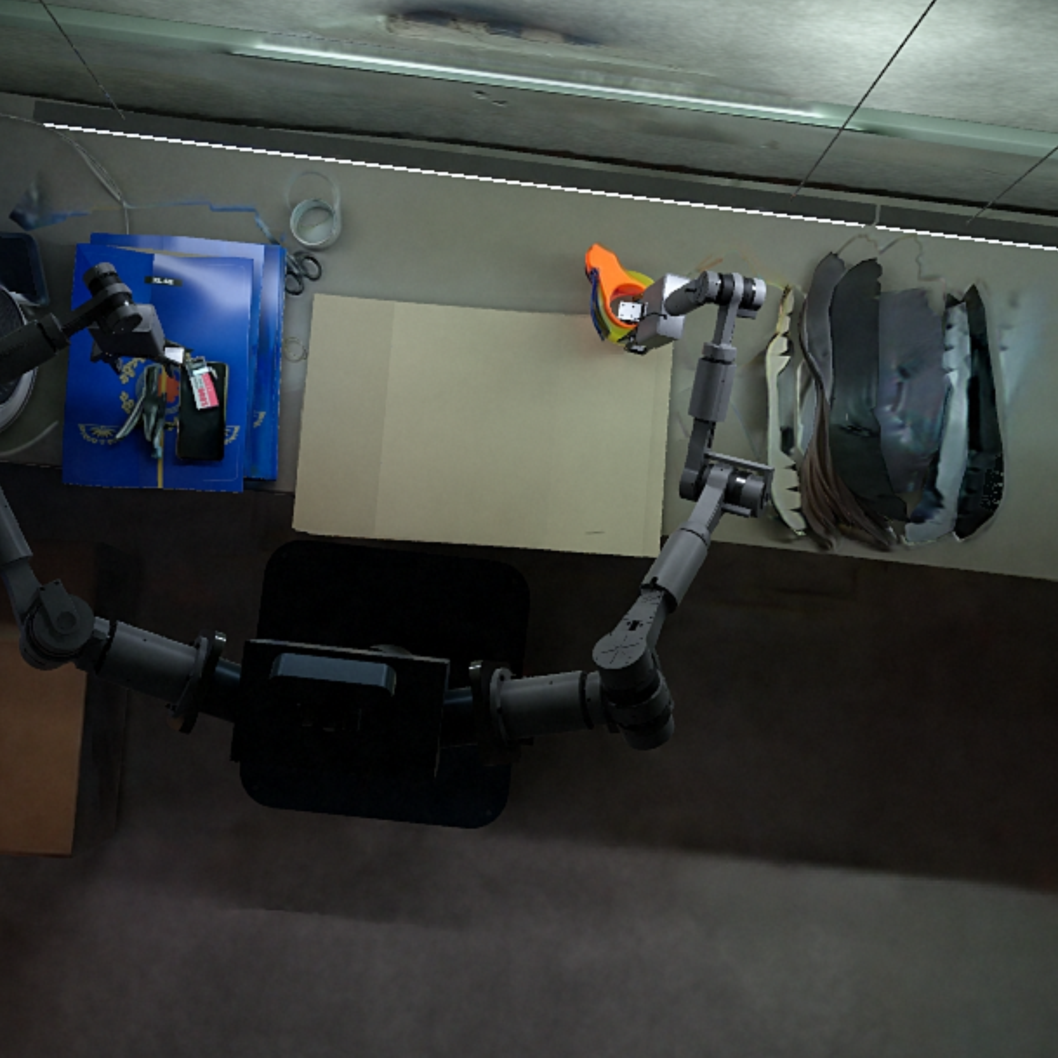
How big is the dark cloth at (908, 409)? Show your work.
Actual size ≈ 35.3 cm
Edges: (904, 493), (916, 288)
Apparent size = √((916 − 904)² + (493 − 288)²) = 205 px
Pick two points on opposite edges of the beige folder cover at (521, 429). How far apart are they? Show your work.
Actual size ≈ 58.1 cm
Edges: (304, 411), (649, 441)
Apparent size = √((649 − 304)² + (441 − 411)²) = 346 px
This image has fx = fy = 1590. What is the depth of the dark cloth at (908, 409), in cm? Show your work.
Depth = focal length × actual size ÷ apparent size = 1590 × 35.3 ÷ 205 = 273.8 cm
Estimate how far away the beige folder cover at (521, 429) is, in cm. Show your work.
Depth = focal length × actual size ÷ apparent size = 1590 × 58.1 ÷ 346 = 267.0 cm
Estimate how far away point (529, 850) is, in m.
3.366
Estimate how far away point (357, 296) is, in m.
2.691
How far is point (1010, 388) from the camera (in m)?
2.735
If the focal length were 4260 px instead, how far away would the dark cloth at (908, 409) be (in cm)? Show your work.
Depth = focal length × actual size ÷ apparent size = 4260 × 35.3 ÷ 205 = 733.6 cm
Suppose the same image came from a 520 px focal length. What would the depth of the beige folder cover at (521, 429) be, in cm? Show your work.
Depth = focal length × actual size ÷ apparent size = 520 × 58.1 ÷ 346 = 87.3 cm
